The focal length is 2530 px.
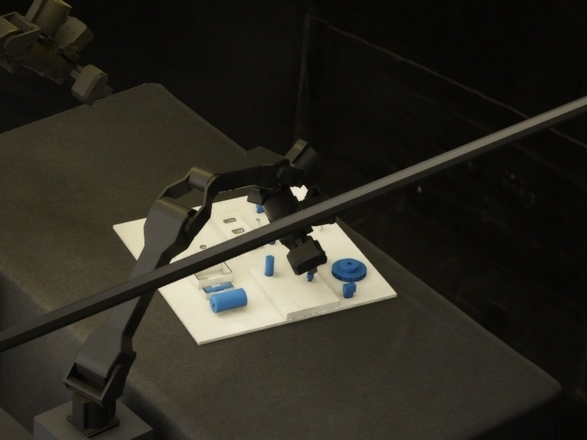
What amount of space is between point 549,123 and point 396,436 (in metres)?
1.275

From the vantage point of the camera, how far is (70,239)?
4572 millimetres

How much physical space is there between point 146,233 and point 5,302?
51.1 centimetres

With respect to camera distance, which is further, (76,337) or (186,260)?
(76,337)

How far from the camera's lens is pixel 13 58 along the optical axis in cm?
429.5

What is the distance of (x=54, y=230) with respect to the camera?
15.070 feet

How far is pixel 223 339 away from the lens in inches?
170.99

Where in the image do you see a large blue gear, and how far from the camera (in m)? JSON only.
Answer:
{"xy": [358, 271], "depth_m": 4.504}

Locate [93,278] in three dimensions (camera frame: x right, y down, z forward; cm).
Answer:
(-35.3, 10.4, 447.4)

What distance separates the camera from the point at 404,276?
14.853ft

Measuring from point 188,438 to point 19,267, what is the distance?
1.824 ft

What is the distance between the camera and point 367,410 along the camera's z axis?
4.201 metres

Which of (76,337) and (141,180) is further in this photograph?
(141,180)

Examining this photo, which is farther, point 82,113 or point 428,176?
point 82,113

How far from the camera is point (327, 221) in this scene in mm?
4377

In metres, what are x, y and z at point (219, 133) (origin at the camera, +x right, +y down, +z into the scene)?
(-0.144, -0.167, 4.893)

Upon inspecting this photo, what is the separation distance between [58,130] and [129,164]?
17.9 centimetres

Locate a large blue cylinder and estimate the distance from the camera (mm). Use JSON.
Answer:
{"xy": [235, 298], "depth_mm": 4388}

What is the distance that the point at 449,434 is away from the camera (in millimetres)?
4160
